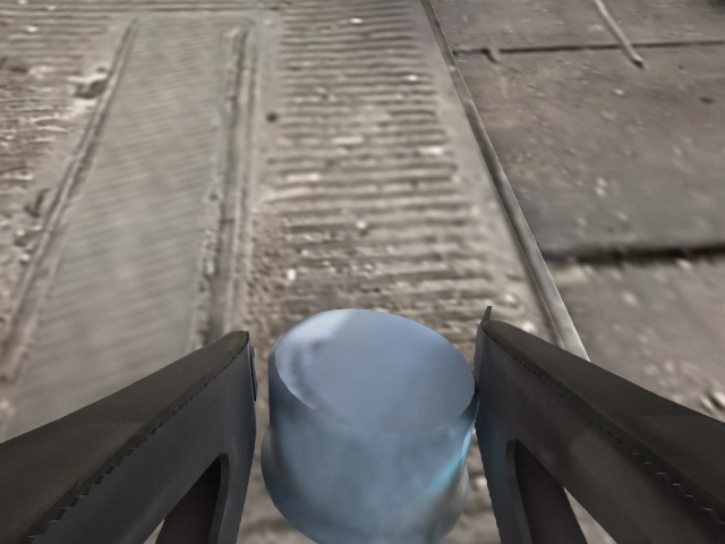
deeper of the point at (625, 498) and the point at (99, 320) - the point at (99, 320)
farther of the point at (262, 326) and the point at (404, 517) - the point at (262, 326)
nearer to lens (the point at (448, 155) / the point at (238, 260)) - the point at (238, 260)
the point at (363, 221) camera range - 16.2 centimeters
